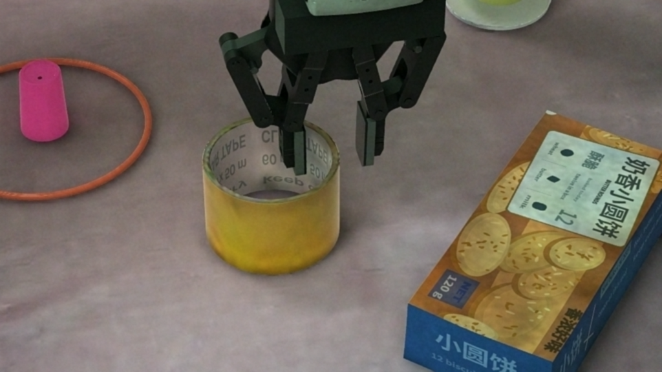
[request] What's the distance to the orange ring @ x=134, y=90 from the camera position? Tell me briefly.
[reply] Roughly 1.44 metres from the viewpoint.
[request] Estimate how far from the lens the pink cup @ x=53, y=123 is. Tell me briefly.
[reply] Close to 1.40 metres.
[request] Find the depth of the point at x=394, y=267. Tell me briefly.
[reply] Looks like 1.32 metres.
[request] Roughly how far is the pink cup @ x=53, y=123 from the orange ring @ x=134, y=90 in the actual scene? Tell me briefly.
[reply] Around 0.07 metres.
[request] distance from the point at x=533, y=312 to the point at x=71, y=38? Tell me briefly.
[reply] Around 0.44 metres.
[request] Compute the depth of the point at x=42, y=243 in camera coordinates. Answer in a sentence.
[reply] I'd say 1.34 metres.
[request] Judging from the image, how far is the point at x=645, y=236 from the point at x=42, y=243? Answer in a sentence.
[reply] I get 0.38 metres.
[request] Determine the distance from the point at x=656, y=217 to the point at x=394, y=267. Tell me briefly.
[reply] About 0.17 metres apart.
